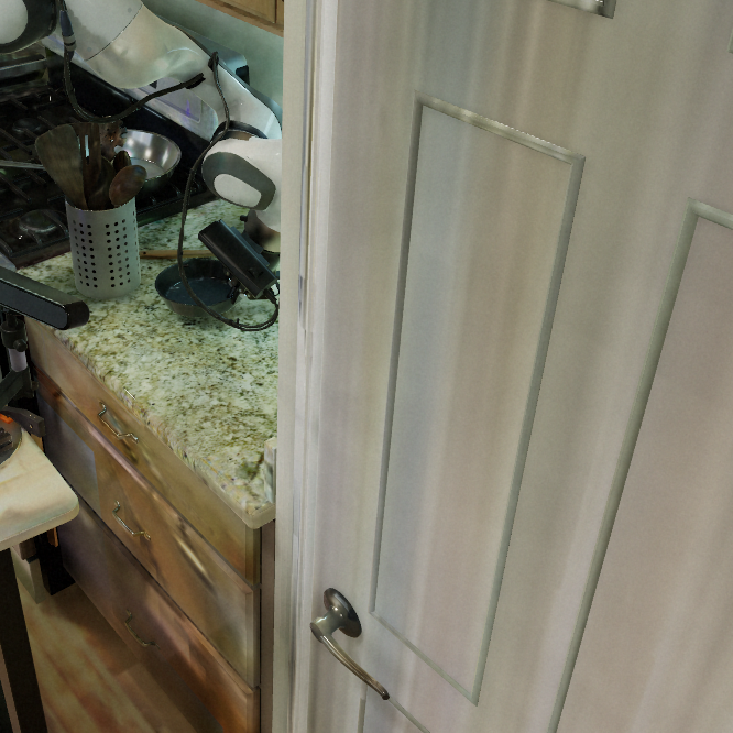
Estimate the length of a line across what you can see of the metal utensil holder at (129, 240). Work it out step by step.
Real span ≈ 11.8 cm
Edges: (70, 248), (138, 243)
Apparent span = √((138 - 70)² + (248 - 243)²) = 68 px
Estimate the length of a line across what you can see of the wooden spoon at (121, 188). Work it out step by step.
Real span ≈ 7.7 cm
Edges: (110, 200), (143, 167)
Apparent span = √((143 - 110)² + (200 - 167)²) = 47 px
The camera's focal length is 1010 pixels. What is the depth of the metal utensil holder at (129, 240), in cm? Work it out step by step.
Distance from the camera = focal length · real span / apparent span = 1010 · 11.8 / 68 = 175.3 cm
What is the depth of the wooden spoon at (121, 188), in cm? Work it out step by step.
Distance from the camera = focal length · real span / apparent span = 1010 · 7.7 / 47 = 165.5 cm
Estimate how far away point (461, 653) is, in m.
1.07
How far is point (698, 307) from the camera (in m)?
0.70
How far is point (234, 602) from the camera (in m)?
1.56
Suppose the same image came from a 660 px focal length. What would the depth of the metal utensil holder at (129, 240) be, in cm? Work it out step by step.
Distance from the camera = focal length · real span / apparent span = 660 · 11.8 / 68 = 114.5 cm
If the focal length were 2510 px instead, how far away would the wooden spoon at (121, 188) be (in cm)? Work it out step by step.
Distance from the camera = focal length · real span / apparent span = 2510 · 7.7 / 47 = 411.2 cm
